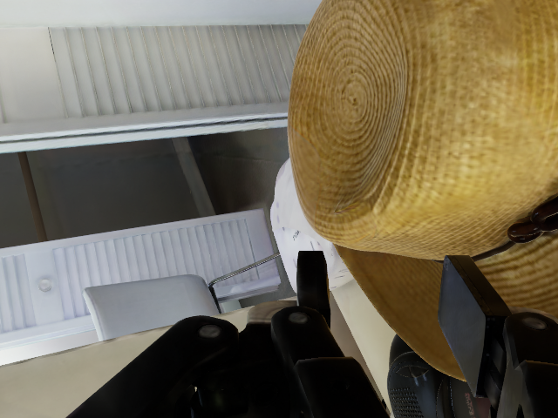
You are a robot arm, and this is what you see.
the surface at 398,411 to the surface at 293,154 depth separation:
3 inches
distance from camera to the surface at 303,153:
14 inches
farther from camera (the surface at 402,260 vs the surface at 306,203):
the surface at 402,260
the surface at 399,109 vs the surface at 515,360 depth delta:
6 inches
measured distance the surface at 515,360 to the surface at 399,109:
7 inches
